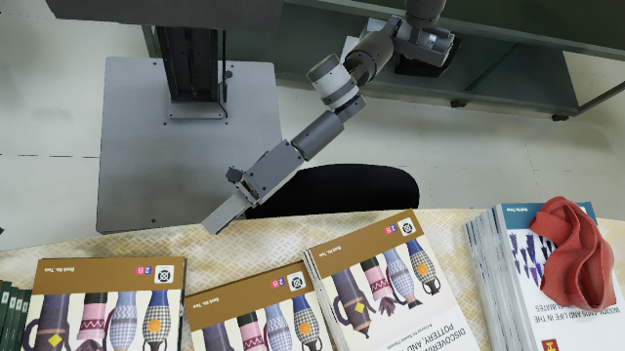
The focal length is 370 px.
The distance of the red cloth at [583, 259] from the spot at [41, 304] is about eight hundred sixty millimetres.
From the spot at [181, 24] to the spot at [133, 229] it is seven hundred nine millimetres.
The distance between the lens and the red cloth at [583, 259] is six hundred twenty-three millimetres.
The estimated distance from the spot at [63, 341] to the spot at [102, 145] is six hundred ninety-two millimetres.
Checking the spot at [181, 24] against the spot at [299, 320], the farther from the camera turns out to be the spot at [299, 320].
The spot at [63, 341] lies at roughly five hundred thirty-seven millimetres from the camera.
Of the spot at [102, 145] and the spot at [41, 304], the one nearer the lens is the spot at [41, 304].
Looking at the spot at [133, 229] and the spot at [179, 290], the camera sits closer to the spot at [179, 290].
